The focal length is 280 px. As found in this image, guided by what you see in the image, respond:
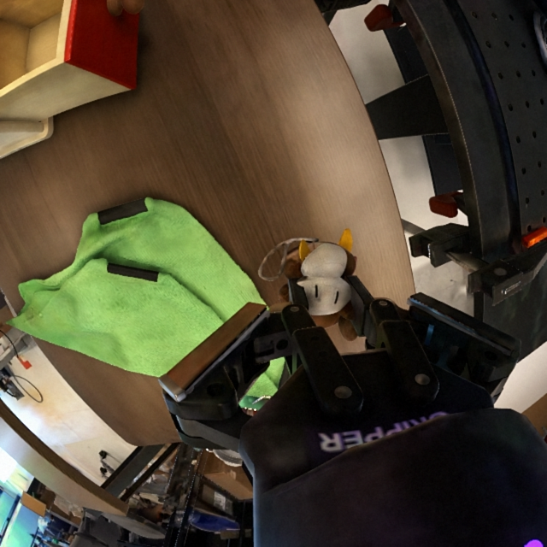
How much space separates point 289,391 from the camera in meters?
0.080

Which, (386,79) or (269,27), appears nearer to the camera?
(269,27)

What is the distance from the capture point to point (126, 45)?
0.420 ft

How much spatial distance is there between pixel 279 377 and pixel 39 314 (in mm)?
272

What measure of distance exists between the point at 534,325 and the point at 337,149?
303 millimetres

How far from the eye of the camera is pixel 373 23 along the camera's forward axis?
0.737 ft

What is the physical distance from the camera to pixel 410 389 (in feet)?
0.223

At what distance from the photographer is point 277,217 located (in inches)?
8.41

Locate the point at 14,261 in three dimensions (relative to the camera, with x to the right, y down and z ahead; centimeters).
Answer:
(-29.6, -1.3, 21.9)

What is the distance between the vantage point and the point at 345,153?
0.194m

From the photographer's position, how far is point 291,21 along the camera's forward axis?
0.150m

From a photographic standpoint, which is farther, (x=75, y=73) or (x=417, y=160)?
(x=417, y=160)

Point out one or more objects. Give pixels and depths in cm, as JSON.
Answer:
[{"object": "green cloth", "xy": [106, 310], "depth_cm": 22.9}]

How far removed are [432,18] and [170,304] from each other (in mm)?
317

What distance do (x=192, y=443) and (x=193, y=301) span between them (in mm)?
161

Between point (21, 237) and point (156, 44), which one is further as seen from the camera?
point (21, 237)

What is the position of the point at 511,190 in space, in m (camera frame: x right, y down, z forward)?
(0.192, -0.067, 0.158)

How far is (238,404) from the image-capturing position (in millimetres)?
81
